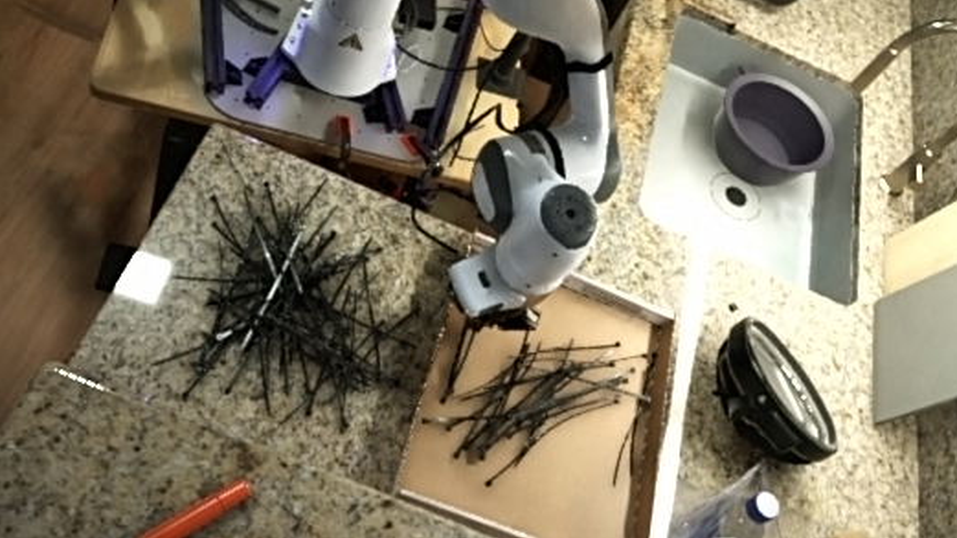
| farthest of the black plastic straps near x=283, y=272 and the pot near x=798, y=140 | pot |
| the pot near x=798, y=140 width estimate (meters) | 0.23 |
| width across the glass pot lid near x=792, y=403 (meters) | 0.20 |
| distance from camera to the glass pot lid near x=792, y=403 (meters) | 1.47 |
